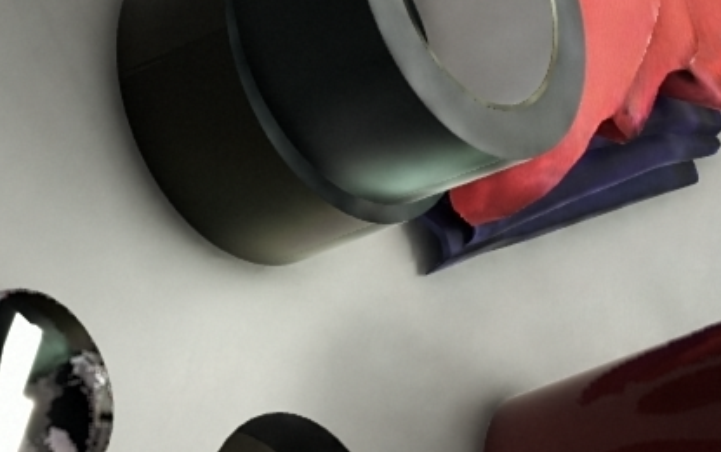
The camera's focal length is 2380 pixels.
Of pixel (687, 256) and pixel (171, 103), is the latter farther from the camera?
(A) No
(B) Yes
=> A
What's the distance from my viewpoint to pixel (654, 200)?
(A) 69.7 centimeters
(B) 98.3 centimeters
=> B
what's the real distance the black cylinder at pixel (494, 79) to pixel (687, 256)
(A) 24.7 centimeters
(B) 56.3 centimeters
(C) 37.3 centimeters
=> A
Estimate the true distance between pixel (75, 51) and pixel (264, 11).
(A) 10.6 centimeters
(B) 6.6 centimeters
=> B
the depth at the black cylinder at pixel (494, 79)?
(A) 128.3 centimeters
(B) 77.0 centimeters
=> B
